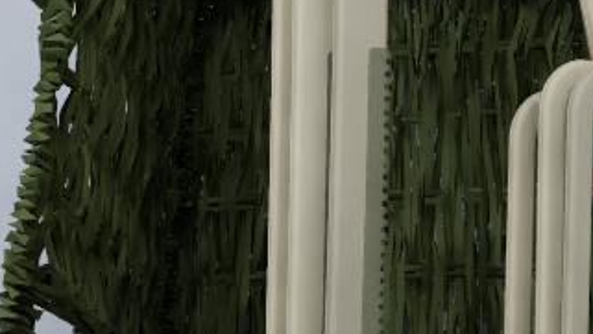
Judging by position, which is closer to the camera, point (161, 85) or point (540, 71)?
point (161, 85)

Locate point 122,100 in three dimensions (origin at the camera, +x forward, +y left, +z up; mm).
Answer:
(226, 48, 18)

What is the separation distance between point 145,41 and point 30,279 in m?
0.094

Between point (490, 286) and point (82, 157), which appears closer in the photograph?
point (82, 157)

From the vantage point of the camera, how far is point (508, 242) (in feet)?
0.613

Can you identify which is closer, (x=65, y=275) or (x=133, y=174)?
(x=65, y=275)

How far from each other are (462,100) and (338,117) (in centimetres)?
14.0

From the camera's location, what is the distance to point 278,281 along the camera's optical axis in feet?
0.547

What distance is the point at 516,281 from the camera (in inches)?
7.30

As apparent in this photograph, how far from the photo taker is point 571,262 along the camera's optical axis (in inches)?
6.91

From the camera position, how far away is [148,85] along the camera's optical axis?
9.83 inches

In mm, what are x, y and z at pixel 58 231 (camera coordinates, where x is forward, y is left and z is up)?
(189, 56, -15)

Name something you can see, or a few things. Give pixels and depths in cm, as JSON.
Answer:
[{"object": "beige clothes hanger", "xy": [361, 48], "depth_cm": 15.9}]

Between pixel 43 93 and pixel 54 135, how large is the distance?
11 millimetres

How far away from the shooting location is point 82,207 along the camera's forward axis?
0.196 metres

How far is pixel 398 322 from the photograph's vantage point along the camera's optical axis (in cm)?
26.4

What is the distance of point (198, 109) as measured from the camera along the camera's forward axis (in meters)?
0.306

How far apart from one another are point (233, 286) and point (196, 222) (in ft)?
0.094
